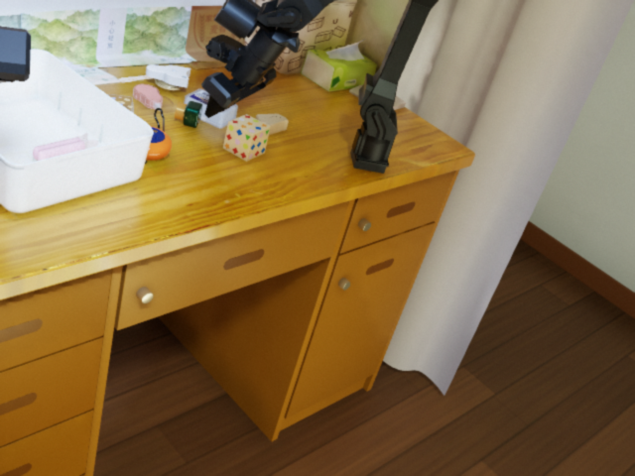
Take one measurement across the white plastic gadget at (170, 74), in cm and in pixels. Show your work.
Physical size ≈ 8.4 cm
Opposite edges: (145, 70), (188, 78)
Apparent size = √((188 − 145)² + (78 − 70)²) = 44 px
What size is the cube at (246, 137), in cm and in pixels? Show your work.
Physical size ≈ 8.1 cm
Opposite edges: (227, 128), (265, 147)
Apparent size = √((265 − 227)² + (147 − 128)²) = 42 px
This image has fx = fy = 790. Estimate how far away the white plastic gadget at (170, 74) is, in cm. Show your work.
Distance = focal length × physical size ÷ apparent size = 790 × 8.4 ÷ 44 = 150.8 cm
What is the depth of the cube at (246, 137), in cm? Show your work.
Distance = focal length × physical size ÷ apparent size = 790 × 8.1 ÷ 42 = 152.4 cm
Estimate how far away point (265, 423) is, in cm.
187.8
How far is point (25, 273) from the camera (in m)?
1.033
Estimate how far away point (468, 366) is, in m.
2.293
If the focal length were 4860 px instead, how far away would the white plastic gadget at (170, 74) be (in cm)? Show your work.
Distance = focal length × physical size ÷ apparent size = 4860 × 8.4 ÷ 44 = 927.8 cm
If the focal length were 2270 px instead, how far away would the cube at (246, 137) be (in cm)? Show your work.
Distance = focal length × physical size ÷ apparent size = 2270 × 8.1 ÷ 42 = 437.8 cm
